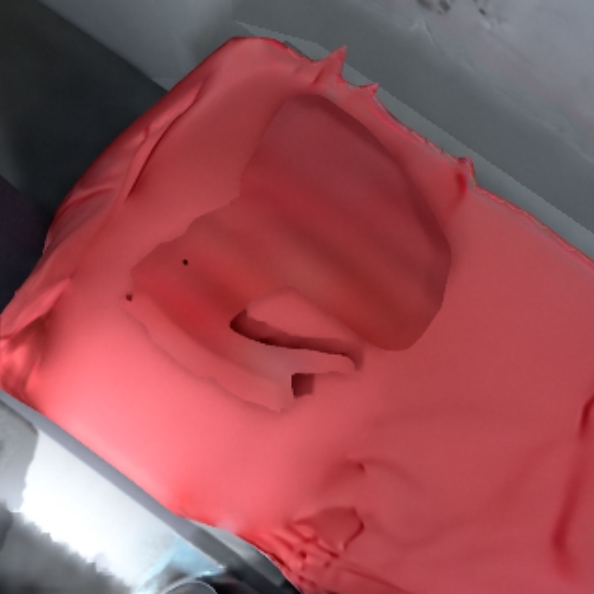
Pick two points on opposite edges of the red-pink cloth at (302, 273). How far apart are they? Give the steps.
True span ≈ 18.0 cm
Edges: (226, 204), (385, 350)
Apparent span = √((385 − 226)² + (350 − 204)²) = 216 px
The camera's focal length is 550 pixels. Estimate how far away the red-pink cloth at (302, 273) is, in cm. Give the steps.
Depth = focal length × true span ÷ apparent span = 550 × 18.0 ÷ 216 = 45.8 cm
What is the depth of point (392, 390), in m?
0.459
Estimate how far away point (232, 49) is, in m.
0.540
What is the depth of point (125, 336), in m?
0.439
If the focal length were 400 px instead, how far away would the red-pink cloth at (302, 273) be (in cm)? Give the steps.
Depth = focal length × true span ÷ apparent span = 400 × 18.0 ÷ 216 = 33.3 cm
